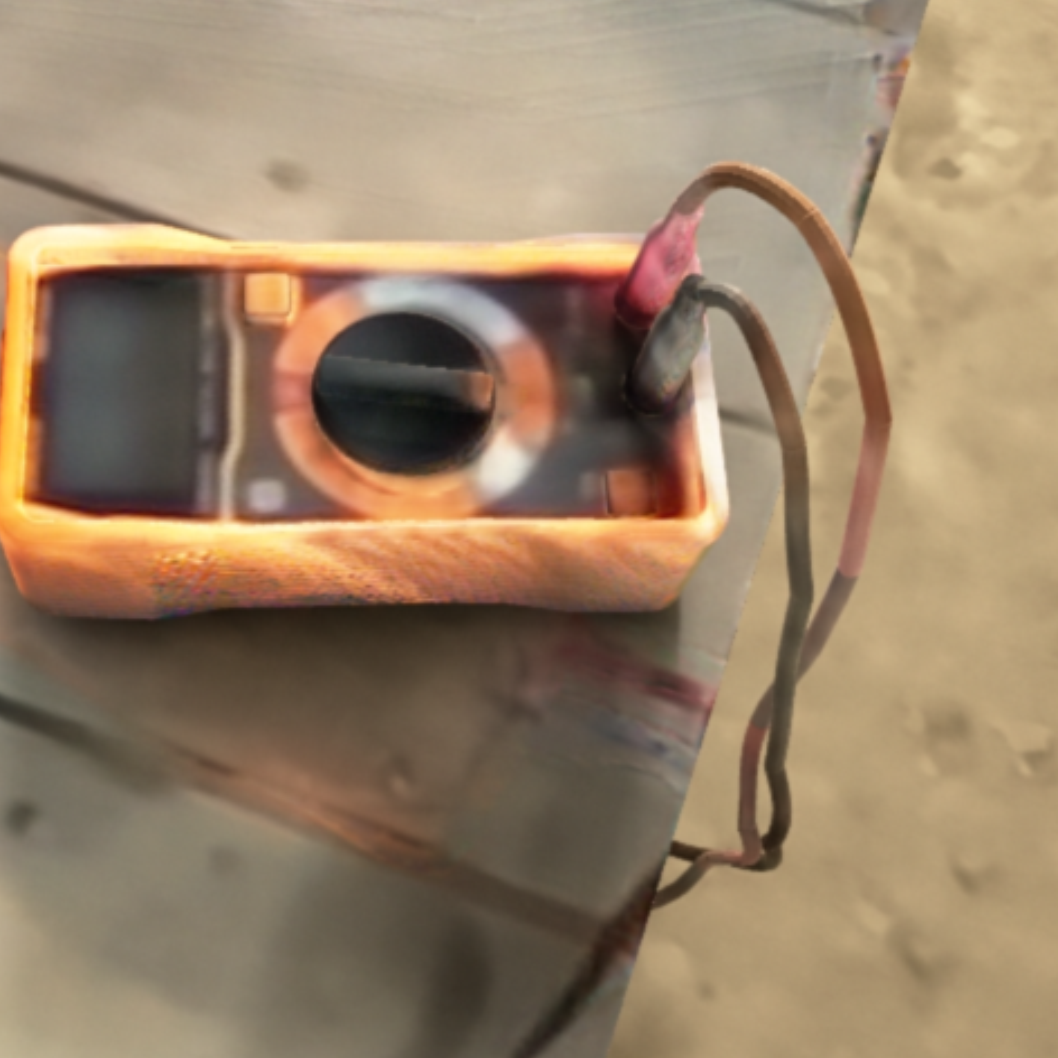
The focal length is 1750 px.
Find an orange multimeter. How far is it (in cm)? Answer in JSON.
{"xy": [530, 406], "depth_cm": 32.0}
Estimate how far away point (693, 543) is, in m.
0.308
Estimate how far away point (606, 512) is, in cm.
31.2
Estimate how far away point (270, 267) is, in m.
0.330
